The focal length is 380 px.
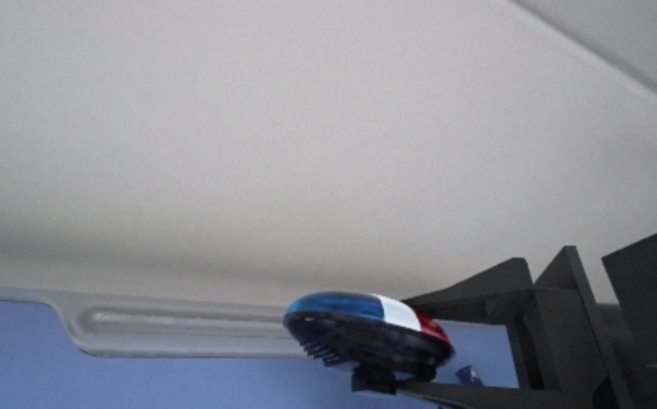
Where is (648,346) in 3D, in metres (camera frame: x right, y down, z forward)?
(0.114, 0.051, 0.150)

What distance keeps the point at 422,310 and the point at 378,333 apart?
61 mm

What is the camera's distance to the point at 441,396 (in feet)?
0.694

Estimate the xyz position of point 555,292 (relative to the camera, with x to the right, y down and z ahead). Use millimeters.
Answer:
(120, 48, 216)

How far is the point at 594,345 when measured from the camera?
202mm

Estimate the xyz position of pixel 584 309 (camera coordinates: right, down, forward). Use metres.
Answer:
(0.130, 0.054, 0.211)

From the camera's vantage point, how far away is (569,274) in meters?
0.226

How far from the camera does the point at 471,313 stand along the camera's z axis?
260mm

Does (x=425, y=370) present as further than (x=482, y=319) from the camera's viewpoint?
No

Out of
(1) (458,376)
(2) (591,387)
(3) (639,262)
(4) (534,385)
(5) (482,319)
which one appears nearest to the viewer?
(3) (639,262)

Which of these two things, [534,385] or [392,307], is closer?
[392,307]

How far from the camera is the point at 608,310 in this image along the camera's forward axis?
0.219 metres

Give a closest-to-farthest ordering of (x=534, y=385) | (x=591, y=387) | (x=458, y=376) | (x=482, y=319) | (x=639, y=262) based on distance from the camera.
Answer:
1. (x=639, y=262)
2. (x=591, y=387)
3. (x=534, y=385)
4. (x=482, y=319)
5. (x=458, y=376)

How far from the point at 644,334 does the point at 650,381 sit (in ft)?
0.228

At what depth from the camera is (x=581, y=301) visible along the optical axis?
0.213m

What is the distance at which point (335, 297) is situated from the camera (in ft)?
0.672

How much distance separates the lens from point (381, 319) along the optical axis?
0.667 ft

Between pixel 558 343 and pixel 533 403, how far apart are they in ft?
0.107

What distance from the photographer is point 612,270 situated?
0.548 ft

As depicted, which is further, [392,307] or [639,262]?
[392,307]

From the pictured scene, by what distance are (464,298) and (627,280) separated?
82 millimetres

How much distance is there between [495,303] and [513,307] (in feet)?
0.038
